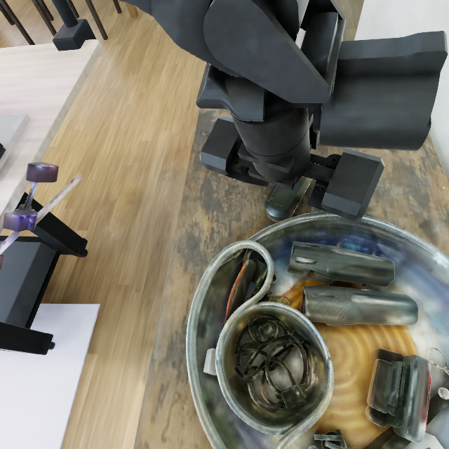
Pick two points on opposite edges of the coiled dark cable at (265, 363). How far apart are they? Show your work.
True size ~ 7.1 cm
Edges: (236, 363), (312, 363)
Size in pixels = 312 - 236 = 76 px
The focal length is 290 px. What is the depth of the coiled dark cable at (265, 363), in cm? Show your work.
Distance from the camera = focal length * true size / size in pixels = 290 * 7.1 / 76 = 27.1 cm
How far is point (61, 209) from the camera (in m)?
1.435
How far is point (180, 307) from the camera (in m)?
0.335
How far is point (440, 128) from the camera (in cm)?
38.8
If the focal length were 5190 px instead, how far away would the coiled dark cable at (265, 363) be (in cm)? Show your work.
Distance from the camera = focal length * true size / size in pixels = 5190 * 7.1 / 76 = 484.9 cm
